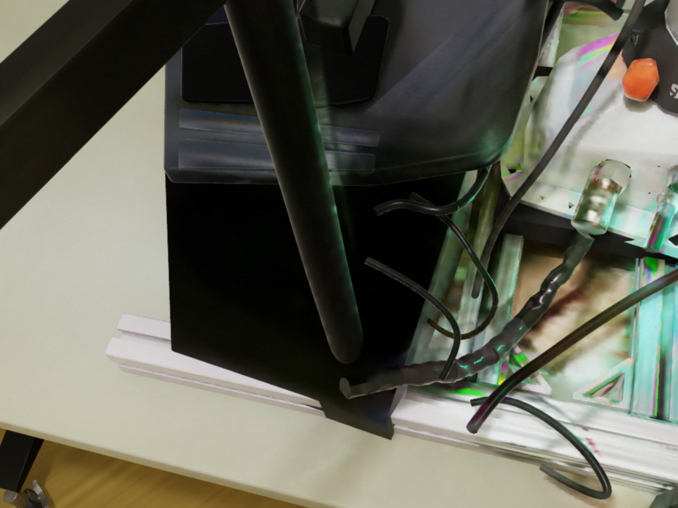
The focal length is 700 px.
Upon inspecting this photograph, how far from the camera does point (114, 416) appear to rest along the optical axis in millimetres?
570

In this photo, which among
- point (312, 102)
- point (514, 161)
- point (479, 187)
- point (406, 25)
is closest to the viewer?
point (312, 102)

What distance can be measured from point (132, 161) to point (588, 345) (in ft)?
1.561

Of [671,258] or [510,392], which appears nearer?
[510,392]

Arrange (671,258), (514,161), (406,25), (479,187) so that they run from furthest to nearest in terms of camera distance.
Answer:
(514,161), (671,258), (406,25), (479,187)

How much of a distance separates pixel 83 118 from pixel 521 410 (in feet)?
1.261

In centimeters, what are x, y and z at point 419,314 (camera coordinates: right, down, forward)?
(5.3, 4.0, 45.7)

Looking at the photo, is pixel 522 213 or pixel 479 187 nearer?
pixel 479 187

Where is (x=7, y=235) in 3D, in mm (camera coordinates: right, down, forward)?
(-329, -19, 694)

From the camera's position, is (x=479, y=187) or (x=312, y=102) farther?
(x=479, y=187)

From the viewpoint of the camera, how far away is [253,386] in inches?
20.65

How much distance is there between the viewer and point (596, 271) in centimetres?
57.2

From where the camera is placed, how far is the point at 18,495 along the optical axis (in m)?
1.368

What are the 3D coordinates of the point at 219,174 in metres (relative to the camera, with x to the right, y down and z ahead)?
(-0.069, -0.046, 0.405)

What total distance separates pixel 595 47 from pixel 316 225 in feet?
0.991

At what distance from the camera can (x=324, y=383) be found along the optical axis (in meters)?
0.495

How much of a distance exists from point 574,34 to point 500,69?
14.40 inches

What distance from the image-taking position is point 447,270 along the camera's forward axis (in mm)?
505

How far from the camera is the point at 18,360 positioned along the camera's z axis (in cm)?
61.3

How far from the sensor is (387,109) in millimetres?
405

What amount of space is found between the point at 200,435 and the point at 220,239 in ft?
0.583

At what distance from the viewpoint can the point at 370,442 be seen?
526mm

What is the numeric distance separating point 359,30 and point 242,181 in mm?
121
